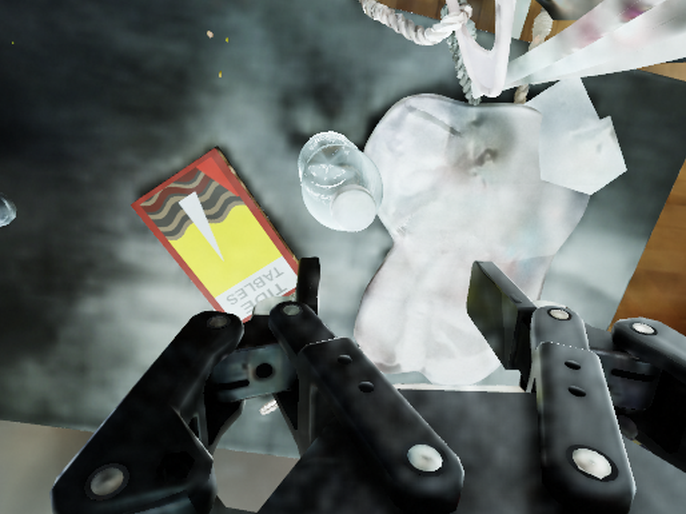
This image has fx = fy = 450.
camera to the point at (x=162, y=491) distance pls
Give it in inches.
Around 2.7 inches.
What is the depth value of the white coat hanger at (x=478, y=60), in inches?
Around 11.9 inches.
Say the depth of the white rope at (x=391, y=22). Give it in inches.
Around 12.7 inches.
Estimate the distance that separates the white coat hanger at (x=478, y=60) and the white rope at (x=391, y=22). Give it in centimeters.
Around 7.2 centimeters.
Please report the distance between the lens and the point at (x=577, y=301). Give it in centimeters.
Around 56.9 centimeters.
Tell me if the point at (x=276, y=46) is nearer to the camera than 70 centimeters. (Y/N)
Y.
